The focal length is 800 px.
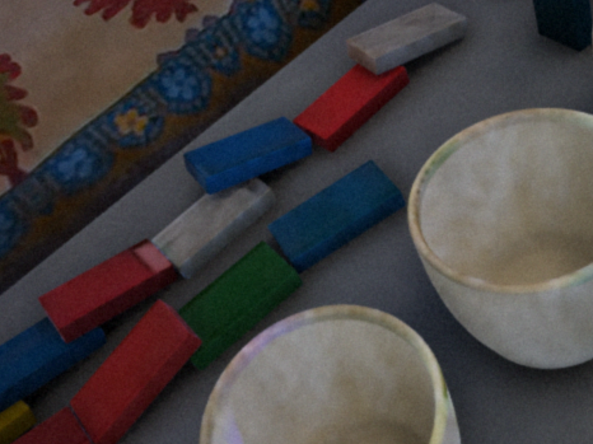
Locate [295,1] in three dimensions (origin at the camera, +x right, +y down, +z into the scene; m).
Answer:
(0.000, -0.173, 0.628)

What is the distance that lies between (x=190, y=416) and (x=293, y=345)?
0.221ft

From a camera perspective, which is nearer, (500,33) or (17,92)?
(500,33)

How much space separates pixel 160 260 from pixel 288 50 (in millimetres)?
378

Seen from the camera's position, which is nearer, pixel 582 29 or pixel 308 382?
pixel 308 382

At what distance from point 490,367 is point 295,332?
6.2 cm

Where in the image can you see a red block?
(62, 433)

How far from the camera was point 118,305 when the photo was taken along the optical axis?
0.279 meters

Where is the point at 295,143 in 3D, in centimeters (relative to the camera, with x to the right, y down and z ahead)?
(0.0, -3.0, 29.9)

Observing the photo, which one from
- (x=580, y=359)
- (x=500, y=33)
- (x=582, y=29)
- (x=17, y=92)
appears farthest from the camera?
(x=17, y=92)

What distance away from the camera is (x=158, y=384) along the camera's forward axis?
25.1cm

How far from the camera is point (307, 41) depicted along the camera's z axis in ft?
2.094

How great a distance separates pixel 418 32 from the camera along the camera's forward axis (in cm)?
31.0

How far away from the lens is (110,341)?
283 millimetres

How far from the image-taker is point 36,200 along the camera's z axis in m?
0.567

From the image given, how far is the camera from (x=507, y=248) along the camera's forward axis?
0.771ft

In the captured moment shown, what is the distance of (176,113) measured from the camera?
1.959 ft

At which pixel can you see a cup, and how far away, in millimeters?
(517,263), 234 millimeters

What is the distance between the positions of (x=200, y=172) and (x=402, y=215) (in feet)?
0.246

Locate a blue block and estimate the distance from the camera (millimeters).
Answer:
(313, 230), 270 millimeters
